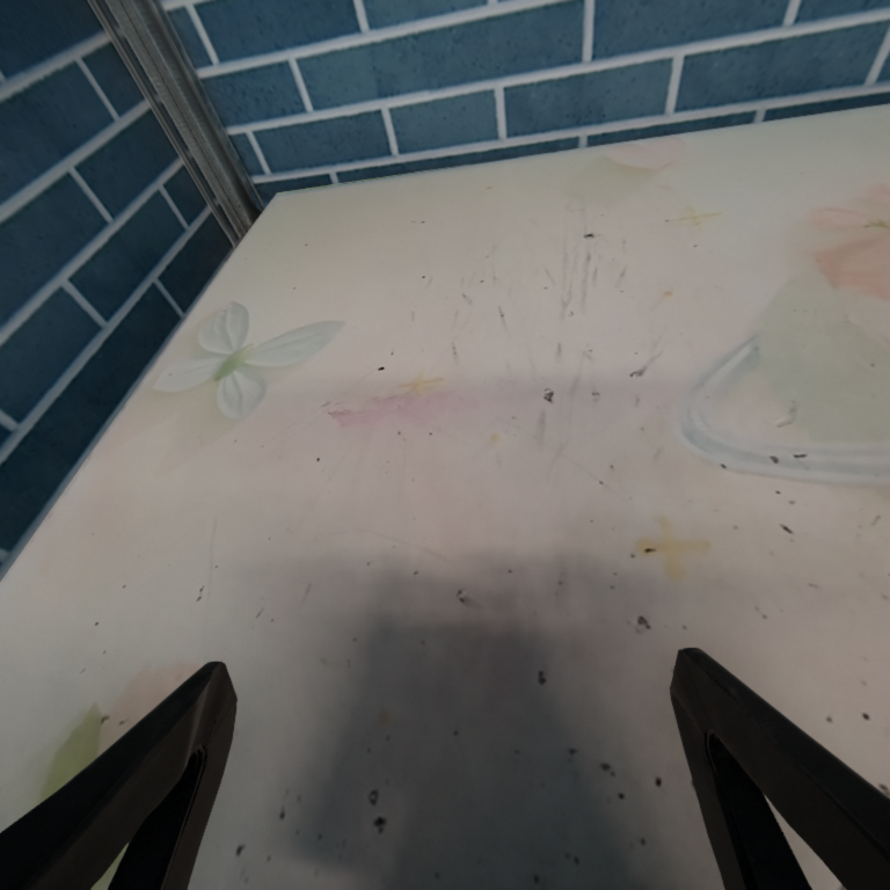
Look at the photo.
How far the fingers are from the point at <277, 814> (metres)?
Close to 0.092 m.
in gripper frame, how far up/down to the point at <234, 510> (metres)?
It's 0.036 m down in the gripper's frame.
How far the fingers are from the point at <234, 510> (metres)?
Close to 0.153 m.
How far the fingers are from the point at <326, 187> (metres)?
Close to 0.431 m.
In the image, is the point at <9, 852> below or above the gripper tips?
The point at <9, 852> appears below the gripper tips in the image.
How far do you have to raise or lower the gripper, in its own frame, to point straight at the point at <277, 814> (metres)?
Shift 0.075 m down.
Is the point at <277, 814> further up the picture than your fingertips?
No.
